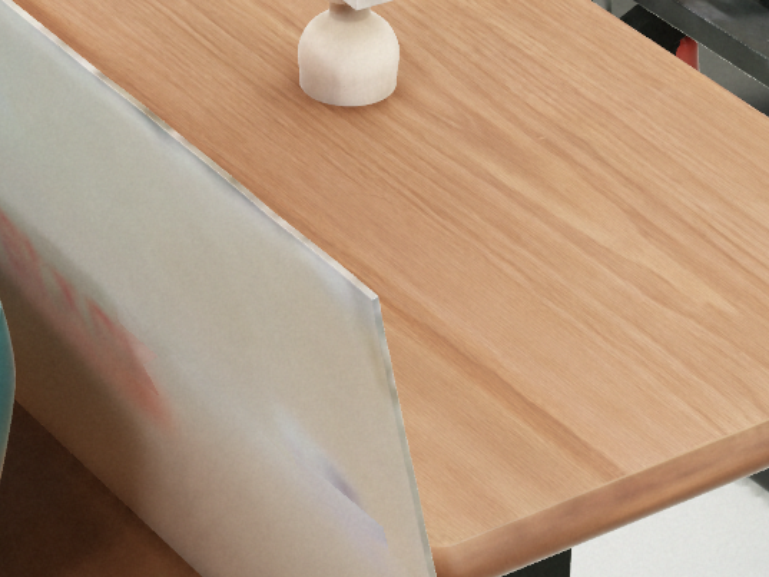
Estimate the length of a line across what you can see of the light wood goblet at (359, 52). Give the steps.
Physical size ≈ 4.8 cm
Edges: (298, 52), (399, 52)
Apparent size = 399 - 298 = 101 px
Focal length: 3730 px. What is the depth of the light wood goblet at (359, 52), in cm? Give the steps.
Depth = focal length × physical size / apparent size = 3730 × 4.8 / 101 = 177.3 cm
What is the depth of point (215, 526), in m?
1.623
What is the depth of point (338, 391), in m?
1.406
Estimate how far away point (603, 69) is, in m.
1.807
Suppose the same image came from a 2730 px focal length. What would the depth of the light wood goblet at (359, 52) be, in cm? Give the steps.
Depth = focal length × physical size / apparent size = 2730 × 4.8 / 101 = 129.7 cm
